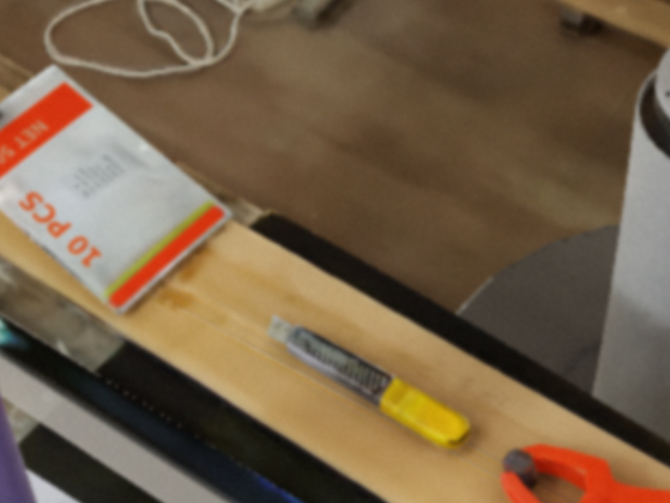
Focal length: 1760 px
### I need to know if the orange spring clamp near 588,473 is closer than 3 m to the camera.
yes

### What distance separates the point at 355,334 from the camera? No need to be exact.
1.3 m

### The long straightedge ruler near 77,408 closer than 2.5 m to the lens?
yes

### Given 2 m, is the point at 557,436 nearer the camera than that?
yes

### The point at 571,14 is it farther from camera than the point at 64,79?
yes

